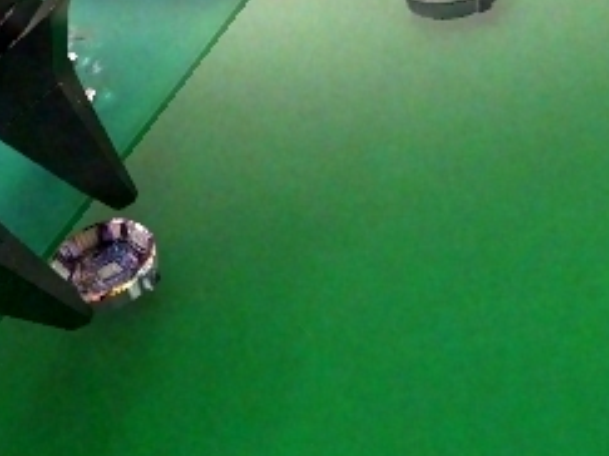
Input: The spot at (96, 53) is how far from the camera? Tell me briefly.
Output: About 398 mm.
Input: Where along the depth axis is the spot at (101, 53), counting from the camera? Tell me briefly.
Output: It's about 397 mm away.
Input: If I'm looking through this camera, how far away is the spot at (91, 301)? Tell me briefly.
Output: Close to 252 mm.
